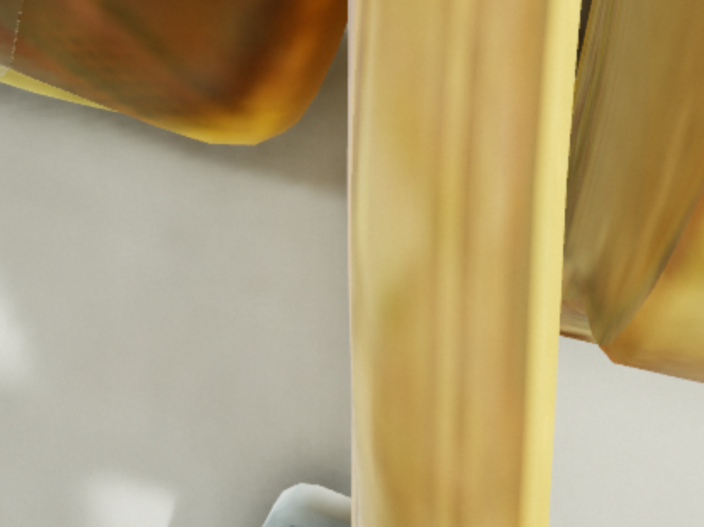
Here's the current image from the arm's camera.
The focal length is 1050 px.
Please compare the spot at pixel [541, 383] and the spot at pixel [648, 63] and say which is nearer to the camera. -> spot at pixel [541, 383]
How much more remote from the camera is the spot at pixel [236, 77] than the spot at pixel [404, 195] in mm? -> 34
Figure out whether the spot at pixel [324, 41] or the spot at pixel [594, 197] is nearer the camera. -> spot at pixel [324, 41]
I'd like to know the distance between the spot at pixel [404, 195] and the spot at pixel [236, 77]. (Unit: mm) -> 38
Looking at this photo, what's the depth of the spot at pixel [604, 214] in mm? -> 106
